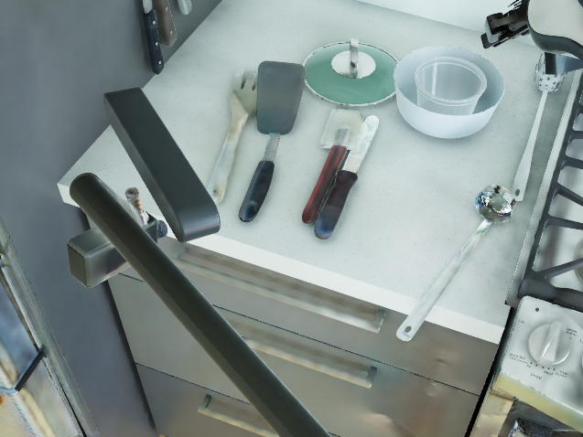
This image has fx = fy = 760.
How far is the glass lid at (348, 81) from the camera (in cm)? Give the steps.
True size ~ 11.6 cm
Endpoints: (347, 106), (351, 38)
Size in pixels = sqrt((351 - 347)**2 + (106 - 38)**2) = 68 px
Depth = focal length * true size / size in pixels = 760 * 11.6 / 68 = 129.6 cm
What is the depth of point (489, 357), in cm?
109.4
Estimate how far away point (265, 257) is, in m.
1.072
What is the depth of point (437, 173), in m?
1.173
